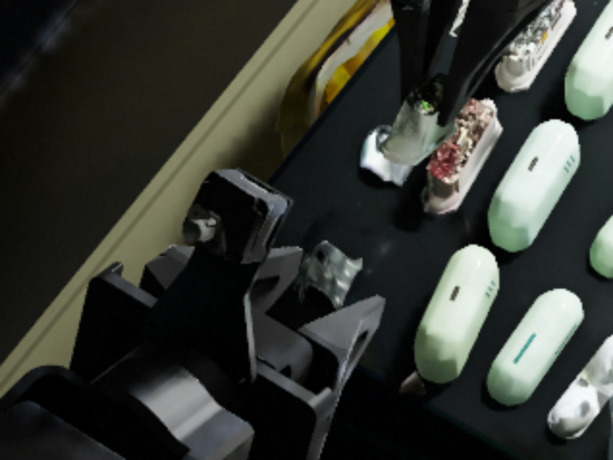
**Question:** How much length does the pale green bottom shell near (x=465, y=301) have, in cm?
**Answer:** 6 centimetres

